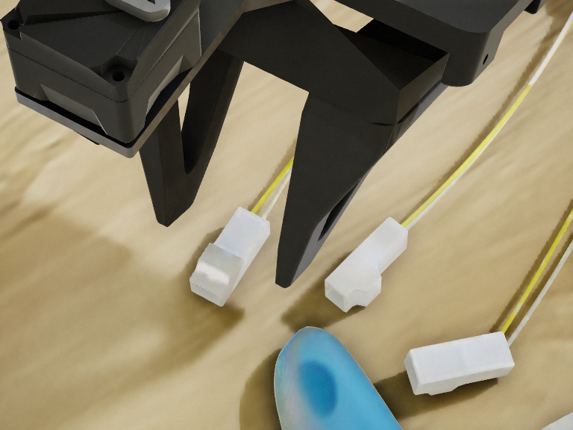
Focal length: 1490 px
Please tell me the depth of the white wire connector seen at <358, 283> as seen from the camera. Report lengths in millimeters.
Answer:
390 mm
Tell me which of the spot at pixel <50, 168> and the spot at pixel <163, 36> sits nearer to the lens.
Answer:
The spot at pixel <163, 36>
how far is the white wire connector seen at <358, 283> from the spot at pixel <106, 236> in real life
Report lengths in millimeters.
Answer:
72 mm
What's the camera depth reading for the spot at pixel <191, 318> (millimeters)?
Answer:
397 mm
Say the depth of the spot at pixel <147, 148>. Report lengths in millimeters.
Answer:
363 mm
What depth does the camera see the spot at pixel <106, 236> at (millimeters)?
Answer:
409 mm
